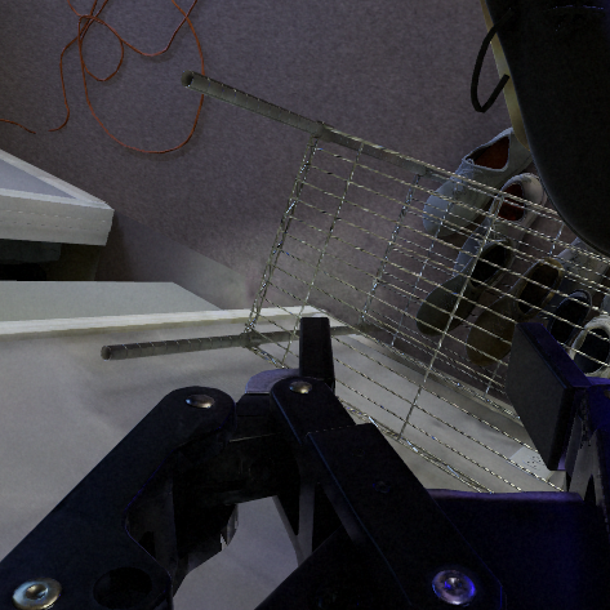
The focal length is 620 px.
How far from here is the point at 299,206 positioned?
174.4 centimetres

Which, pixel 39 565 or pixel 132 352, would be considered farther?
pixel 132 352

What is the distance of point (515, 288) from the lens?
3.960 feet

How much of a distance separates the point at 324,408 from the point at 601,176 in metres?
0.284

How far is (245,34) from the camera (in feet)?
6.010

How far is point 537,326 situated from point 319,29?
5.608 ft

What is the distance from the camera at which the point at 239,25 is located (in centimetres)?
184.4

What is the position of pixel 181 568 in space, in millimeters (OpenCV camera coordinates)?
(-22, 46, 108)

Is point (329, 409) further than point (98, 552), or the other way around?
point (329, 409)

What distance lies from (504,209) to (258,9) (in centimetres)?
94.6

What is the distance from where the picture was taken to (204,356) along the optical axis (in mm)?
1145

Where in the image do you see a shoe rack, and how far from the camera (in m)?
(230, 341), 1.065 m

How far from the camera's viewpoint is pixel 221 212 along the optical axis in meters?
1.901

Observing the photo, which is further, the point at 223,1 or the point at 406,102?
the point at 223,1

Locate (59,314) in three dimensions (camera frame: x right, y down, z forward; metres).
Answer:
(-0.567, 0.022, 1.458)

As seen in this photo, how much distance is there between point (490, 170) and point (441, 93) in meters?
0.287

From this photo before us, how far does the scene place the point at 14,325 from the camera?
0.981 metres

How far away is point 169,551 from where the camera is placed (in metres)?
0.102
